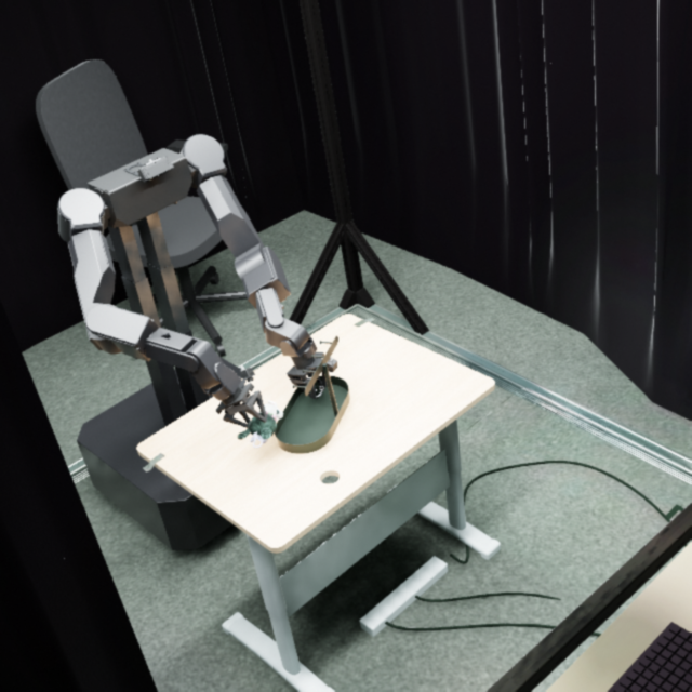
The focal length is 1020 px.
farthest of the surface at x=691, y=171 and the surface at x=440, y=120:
The surface at x=440, y=120
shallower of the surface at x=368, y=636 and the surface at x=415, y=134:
The surface at x=368, y=636
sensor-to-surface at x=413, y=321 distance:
399cm
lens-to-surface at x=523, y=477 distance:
334cm
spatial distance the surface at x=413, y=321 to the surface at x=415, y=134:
84cm
